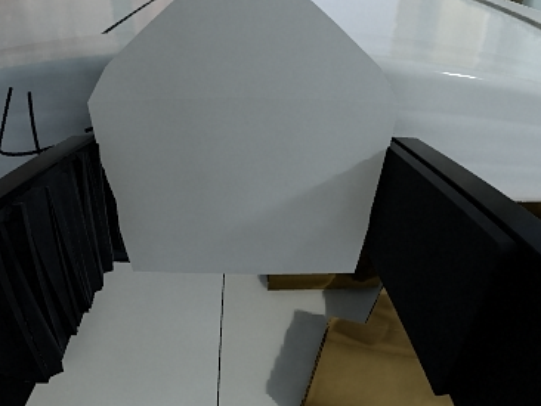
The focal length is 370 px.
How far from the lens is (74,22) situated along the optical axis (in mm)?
128

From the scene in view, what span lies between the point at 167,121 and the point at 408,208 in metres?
0.047

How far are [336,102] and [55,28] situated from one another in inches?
4.93

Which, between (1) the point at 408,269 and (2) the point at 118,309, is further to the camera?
(2) the point at 118,309

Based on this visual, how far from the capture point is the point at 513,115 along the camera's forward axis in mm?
97

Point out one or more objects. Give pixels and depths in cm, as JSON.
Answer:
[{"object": "small white block", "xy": [229, 177], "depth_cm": 7.7}]

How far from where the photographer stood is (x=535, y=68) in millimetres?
106

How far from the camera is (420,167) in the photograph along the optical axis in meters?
0.061

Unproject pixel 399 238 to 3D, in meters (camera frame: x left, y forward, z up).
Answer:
(-0.024, 0.067, -0.007)

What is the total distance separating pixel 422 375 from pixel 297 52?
0.706 meters

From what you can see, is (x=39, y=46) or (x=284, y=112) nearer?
(x=284, y=112)

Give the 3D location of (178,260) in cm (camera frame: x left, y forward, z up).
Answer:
(2.4, 9.2, -1.5)

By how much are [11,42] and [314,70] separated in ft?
0.416

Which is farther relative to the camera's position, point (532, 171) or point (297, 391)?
point (297, 391)

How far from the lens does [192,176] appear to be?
0.249 ft

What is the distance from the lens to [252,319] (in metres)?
0.703

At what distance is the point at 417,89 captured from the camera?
3.58 inches

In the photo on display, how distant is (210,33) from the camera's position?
57 millimetres
